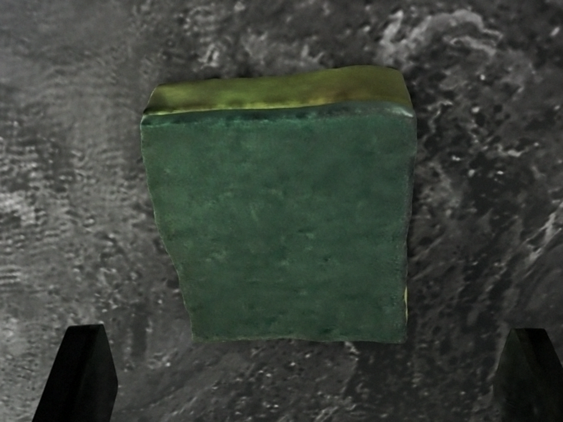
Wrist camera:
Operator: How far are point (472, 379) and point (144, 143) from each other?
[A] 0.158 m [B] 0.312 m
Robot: A
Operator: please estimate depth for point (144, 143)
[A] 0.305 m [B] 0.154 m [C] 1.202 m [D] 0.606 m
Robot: B
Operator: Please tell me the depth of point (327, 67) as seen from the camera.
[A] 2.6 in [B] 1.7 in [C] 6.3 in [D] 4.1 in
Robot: C
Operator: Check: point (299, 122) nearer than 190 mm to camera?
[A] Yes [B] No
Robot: A
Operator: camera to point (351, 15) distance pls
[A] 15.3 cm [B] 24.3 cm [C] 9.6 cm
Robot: A
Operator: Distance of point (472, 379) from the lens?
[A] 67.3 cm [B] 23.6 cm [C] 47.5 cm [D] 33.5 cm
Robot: B
